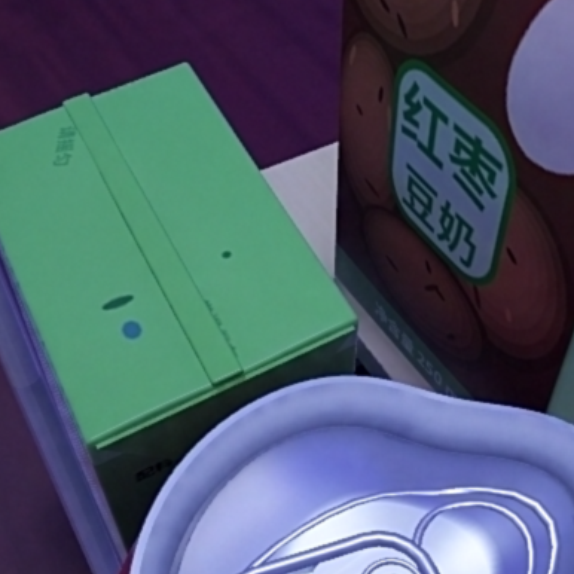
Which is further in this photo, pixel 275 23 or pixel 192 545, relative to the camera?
pixel 275 23

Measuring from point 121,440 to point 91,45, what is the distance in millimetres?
269

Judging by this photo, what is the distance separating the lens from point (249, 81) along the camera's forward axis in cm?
33.7

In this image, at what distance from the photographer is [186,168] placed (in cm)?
14.4

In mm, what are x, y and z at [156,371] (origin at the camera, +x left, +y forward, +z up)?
(17, 119, -11)

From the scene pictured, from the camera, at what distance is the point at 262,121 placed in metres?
0.322

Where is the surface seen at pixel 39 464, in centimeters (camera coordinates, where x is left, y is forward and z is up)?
(6.3, 23.0, -4.6)

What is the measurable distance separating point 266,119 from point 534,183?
0.212m

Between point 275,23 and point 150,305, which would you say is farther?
point 275,23

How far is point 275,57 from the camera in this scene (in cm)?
34.7

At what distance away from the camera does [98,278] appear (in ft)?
0.429

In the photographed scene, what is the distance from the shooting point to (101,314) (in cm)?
12.6

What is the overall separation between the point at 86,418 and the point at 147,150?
0.050m

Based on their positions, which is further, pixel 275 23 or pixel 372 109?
pixel 275 23

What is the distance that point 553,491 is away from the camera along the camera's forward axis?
101 millimetres

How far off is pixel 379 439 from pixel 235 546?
2.2 cm

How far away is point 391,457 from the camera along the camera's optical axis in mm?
105

